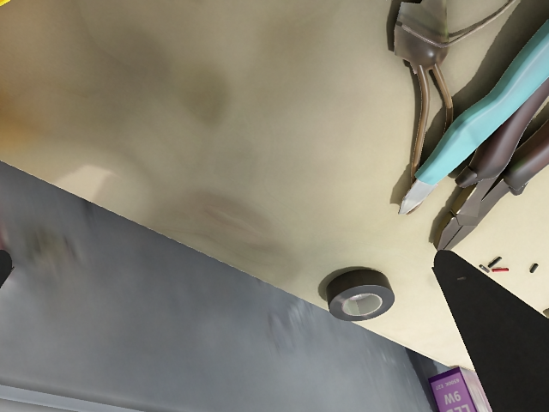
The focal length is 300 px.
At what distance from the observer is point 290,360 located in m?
0.329

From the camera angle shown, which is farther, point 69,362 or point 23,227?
point 23,227

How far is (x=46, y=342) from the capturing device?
0.202 m

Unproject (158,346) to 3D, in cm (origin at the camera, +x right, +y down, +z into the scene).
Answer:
(-9.6, 11.6, 24.7)

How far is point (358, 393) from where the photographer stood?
14.50 inches

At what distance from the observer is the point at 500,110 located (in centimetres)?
17.7

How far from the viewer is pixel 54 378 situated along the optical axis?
194mm

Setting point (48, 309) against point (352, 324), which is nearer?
point (48, 309)

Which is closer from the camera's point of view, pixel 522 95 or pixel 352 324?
pixel 522 95

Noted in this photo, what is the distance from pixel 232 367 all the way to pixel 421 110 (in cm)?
26.6

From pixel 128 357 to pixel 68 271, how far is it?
0.266 ft

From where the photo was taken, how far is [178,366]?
0.815ft

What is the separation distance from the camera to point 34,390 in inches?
7.28

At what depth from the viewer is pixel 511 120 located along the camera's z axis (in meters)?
0.185

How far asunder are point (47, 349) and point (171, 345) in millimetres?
87

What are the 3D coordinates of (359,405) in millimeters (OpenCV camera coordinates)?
(102, 239, 358)

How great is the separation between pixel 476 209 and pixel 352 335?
269 mm

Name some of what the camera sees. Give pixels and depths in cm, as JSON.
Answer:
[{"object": "large dark red handled pliers", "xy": [515, 170], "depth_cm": 21.1}, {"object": "black tape roll", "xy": [344, 299], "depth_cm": 29.3}]
